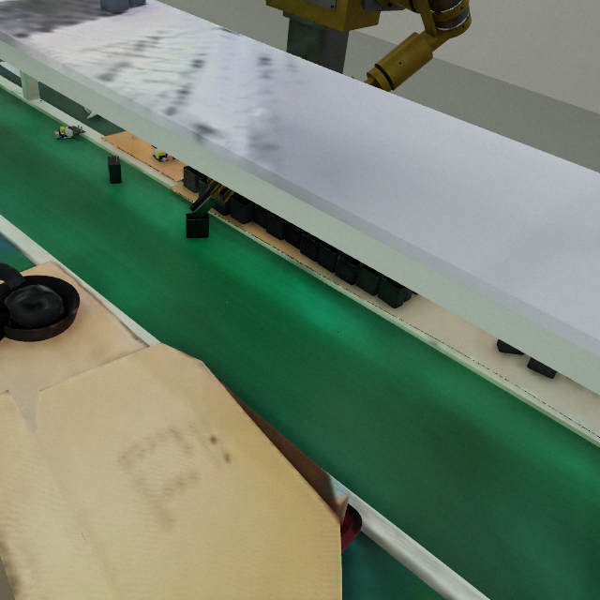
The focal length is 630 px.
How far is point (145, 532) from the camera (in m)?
0.75
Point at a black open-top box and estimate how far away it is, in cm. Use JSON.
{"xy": [196, 232], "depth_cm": 147.6}
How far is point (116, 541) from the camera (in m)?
0.73
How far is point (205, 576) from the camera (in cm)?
70.9
